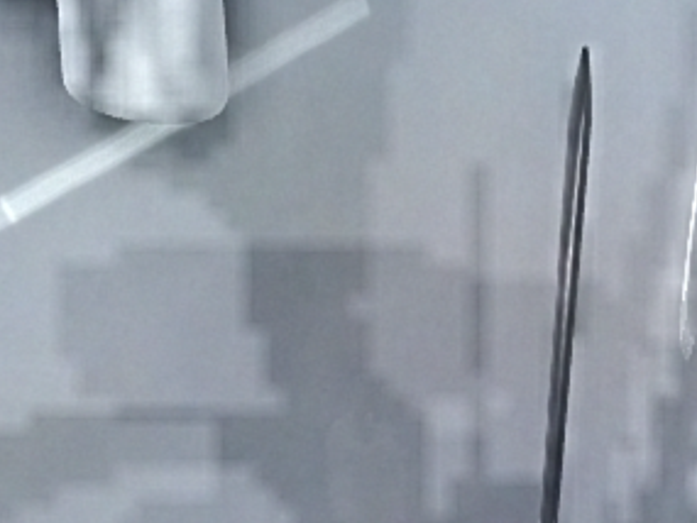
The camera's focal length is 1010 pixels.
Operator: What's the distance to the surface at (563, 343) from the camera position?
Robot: 119 millimeters
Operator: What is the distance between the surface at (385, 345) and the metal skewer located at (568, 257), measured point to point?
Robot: 69 millimeters
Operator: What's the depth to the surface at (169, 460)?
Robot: 178 millimeters
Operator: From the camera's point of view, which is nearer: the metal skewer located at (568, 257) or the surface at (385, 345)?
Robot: the metal skewer located at (568, 257)
